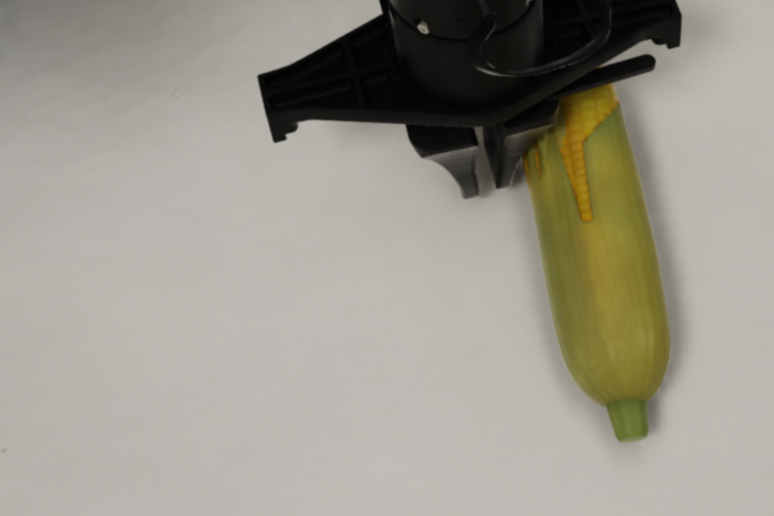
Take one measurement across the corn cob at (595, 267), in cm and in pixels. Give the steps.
Real span ≈ 4.7 cm
Opposite edges: (544, 278), (658, 255)
Span in the image = √((658 - 544)² + (278 - 255)²) = 116 px
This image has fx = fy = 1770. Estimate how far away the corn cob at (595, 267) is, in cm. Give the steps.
Depth = focal length · real span / span in the image = 1770 · 4.7 / 116 = 71.7 cm
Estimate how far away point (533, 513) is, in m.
0.703
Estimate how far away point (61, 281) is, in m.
0.752
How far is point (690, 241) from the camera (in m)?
0.754
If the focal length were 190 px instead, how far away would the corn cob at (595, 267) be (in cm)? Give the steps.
Depth = focal length · real span / span in the image = 190 · 4.7 / 116 = 7.7 cm
